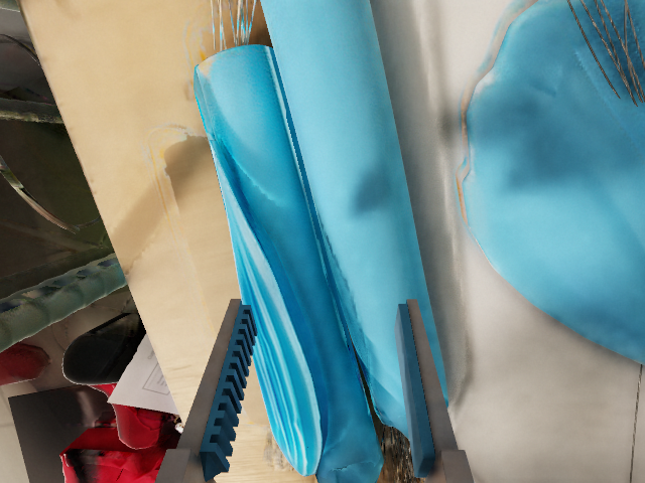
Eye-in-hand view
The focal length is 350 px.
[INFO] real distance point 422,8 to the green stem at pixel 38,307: 25 cm
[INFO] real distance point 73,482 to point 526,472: 63 cm
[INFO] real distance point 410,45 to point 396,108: 3 cm
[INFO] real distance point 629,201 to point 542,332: 8 cm
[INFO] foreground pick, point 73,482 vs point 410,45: point 410,45
